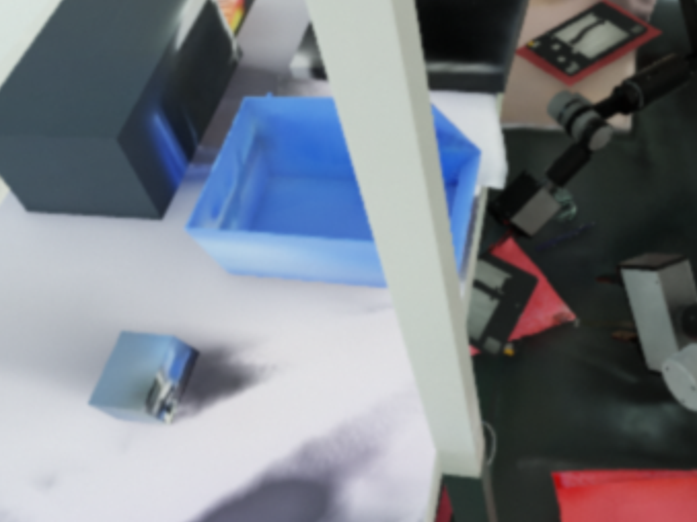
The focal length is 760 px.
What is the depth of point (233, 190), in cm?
90.1
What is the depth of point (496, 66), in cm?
103.6
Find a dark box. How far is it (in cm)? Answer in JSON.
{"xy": [107, 126], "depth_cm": 88.8}
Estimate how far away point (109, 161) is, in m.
0.91
